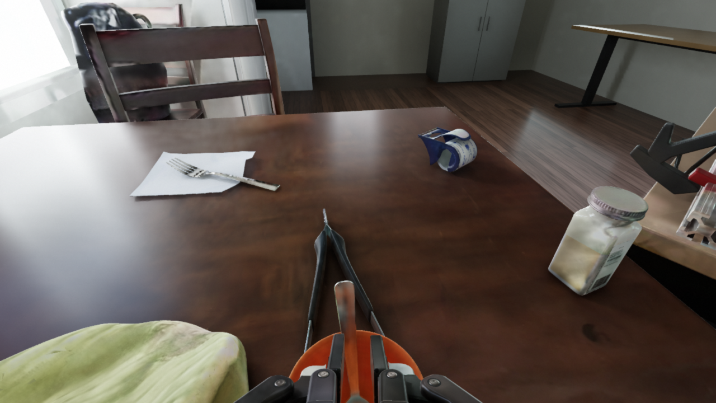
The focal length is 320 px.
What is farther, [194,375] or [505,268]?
[505,268]

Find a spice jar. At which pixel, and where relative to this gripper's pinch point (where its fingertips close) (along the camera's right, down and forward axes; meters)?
(598, 239), offset (0.223, -0.053, 0.106)

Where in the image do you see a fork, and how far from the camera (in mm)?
(255, 182), 503 mm

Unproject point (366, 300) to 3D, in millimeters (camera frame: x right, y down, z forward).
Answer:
(8, 92, 295)

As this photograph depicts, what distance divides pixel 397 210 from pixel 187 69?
1596 mm

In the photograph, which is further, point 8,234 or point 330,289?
point 8,234

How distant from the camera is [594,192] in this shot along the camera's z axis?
0.974ft

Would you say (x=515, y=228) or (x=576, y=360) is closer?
(x=576, y=360)

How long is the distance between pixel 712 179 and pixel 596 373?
0.345m

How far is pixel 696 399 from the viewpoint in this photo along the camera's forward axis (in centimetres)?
24.6

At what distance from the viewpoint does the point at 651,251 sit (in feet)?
1.311

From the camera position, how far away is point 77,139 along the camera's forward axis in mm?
658

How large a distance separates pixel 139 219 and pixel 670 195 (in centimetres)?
75.0

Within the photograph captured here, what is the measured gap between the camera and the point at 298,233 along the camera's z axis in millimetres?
410

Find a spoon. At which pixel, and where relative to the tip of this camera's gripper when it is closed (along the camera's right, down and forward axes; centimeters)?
(350, 330), offset (-0.5, -0.9, 0.8)

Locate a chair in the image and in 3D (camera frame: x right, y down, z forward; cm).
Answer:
(234,42), at (-32.7, -41.8, 83.6)

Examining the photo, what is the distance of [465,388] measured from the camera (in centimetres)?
25.2

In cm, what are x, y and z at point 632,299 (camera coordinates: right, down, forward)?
(28.1, 10.0, 32.5)

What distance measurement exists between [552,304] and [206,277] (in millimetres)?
365

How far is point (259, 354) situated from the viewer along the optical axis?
0.276 metres

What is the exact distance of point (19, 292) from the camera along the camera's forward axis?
331mm
